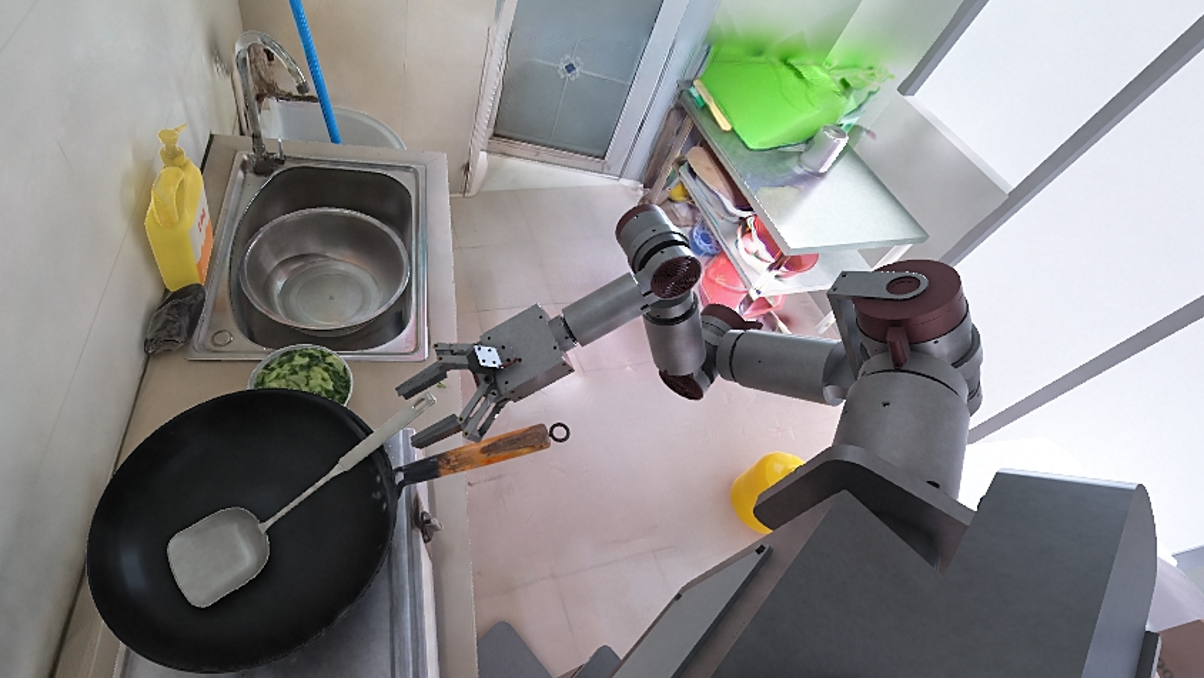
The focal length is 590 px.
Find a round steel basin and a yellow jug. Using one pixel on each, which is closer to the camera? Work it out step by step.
Round steel basin: at (344, 274), depth ≈ 138.2 cm
Yellow jug: at (189, 247), depth ≈ 99.4 cm
Compare the depths: 99.4 < 138.2
Closer to the camera: yellow jug
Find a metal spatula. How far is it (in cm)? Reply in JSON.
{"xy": [197, 550], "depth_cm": 70.9}
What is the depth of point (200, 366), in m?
1.002
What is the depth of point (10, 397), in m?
0.641
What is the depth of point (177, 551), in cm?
70.2
